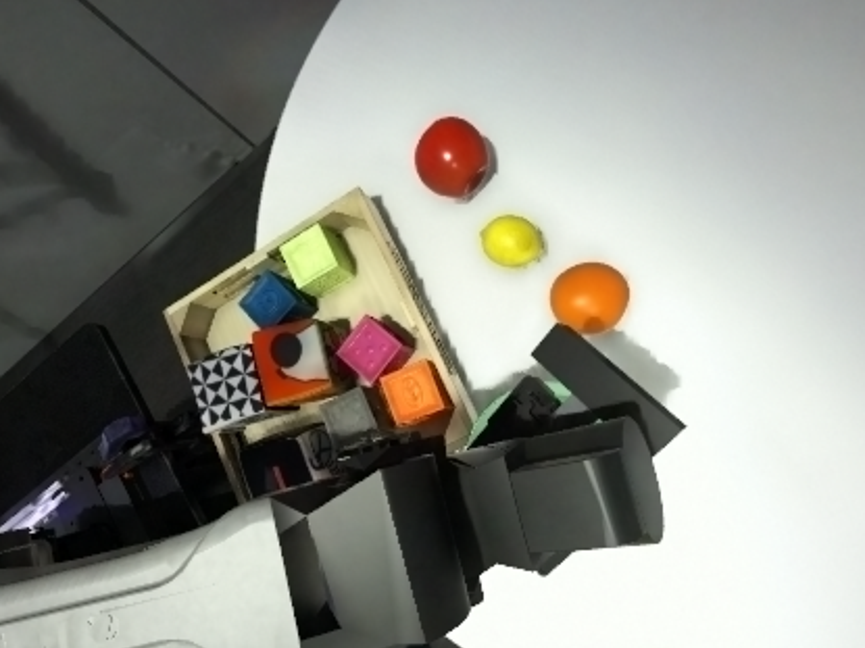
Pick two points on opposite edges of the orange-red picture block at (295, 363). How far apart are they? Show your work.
Physical size ≈ 8.4 cm
Endpoints: (258, 371), (337, 354)
Size in the image = √((337 - 258)² + (371 - 354)²) = 81 px
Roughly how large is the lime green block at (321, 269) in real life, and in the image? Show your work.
Physical size ≈ 7.4 cm
Endpoints: (302, 231), (332, 291)
Size in the image = √((332 - 302)² + (291 - 231)²) = 67 px
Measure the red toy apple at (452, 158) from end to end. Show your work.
Physical size ≈ 7.6 cm
Endpoints: (423, 135), (481, 181)
Size in the image = √((481 - 423)² + (181 - 135)²) = 74 px
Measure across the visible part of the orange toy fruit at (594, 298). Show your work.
Physical size ≈ 7.0 cm
Endpoints: (550, 298), (628, 298)
Size in the image = 628 - 550 = 78 px
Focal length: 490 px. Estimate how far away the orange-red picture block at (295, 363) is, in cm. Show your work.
Distance = focal length · physical size / size in the image = 490 · 8.4 / 81 = 50.8 cm
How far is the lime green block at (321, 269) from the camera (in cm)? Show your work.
Distance = focal length · physical size / size in the image = 490 · 7.4 / 67 = 54.1 cm
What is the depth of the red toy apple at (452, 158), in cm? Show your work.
Distance = focal length · physical size / size in the image = 490 · 7.6 / 74 = 50.3 cm
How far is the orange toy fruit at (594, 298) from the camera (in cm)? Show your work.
Distance = focal length · physical size / size in the image = 490 · 7.0 / 78 = 44.0 cm
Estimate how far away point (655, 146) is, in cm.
49.6
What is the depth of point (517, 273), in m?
0.528
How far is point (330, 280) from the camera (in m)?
0.549
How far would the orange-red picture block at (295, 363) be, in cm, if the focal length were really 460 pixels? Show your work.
Distance = focal length · physical size / size in the image = 460 · 8.4 / 81 = 47.7 cm
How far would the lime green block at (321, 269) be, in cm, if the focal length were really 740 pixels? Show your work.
Distance = focal length · physical size / size in the image = 740 · 7.4 / 67 = 81.7 cm
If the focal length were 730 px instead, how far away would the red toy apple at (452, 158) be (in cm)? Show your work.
Distance = focal length · physical size / size in the image = 730 · 7.6 / 74 = 75.0 cm
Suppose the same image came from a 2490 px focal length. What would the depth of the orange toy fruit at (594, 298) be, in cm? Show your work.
Distance = focal length · physical size / size in the image = 2490 · 7.0 / 78 = 223.5 cm
